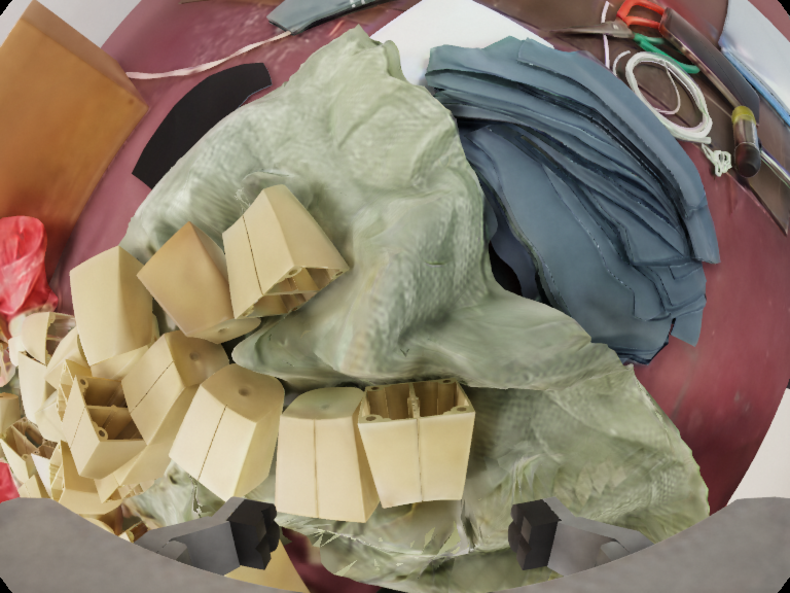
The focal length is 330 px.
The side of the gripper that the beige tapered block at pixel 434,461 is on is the right.
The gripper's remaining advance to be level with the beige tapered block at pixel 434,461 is 64 mm.
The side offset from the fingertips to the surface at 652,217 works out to 154 mm to the right.
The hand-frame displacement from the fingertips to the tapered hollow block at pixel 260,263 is 72 mm to the left, 98 mm up and 73 mm forward.
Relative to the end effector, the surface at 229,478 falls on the left.
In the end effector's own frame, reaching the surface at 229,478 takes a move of 97 mm to the left, 28 mm down and 74 mm forward.
